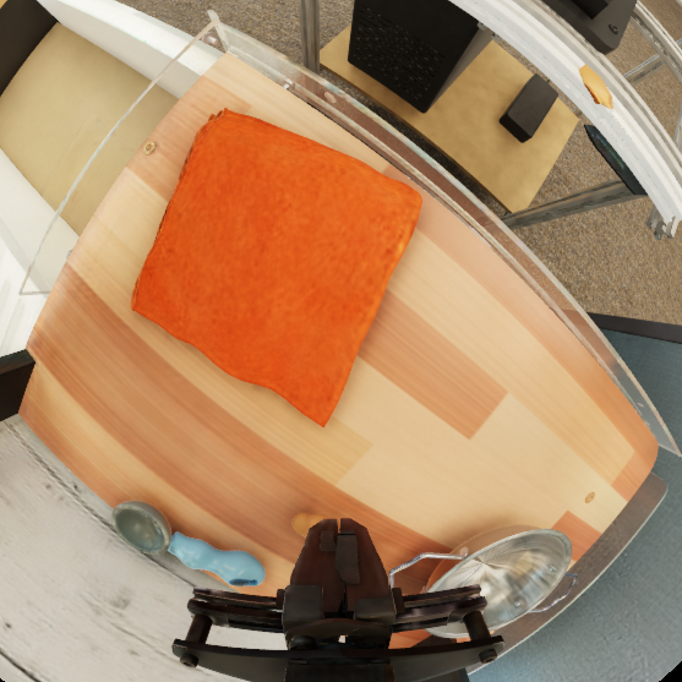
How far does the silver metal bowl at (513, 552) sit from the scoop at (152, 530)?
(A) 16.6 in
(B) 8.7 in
B
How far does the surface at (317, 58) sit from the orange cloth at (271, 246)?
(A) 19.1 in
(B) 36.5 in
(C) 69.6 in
A
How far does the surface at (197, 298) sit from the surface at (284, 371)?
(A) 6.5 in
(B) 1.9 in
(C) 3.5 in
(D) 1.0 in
B
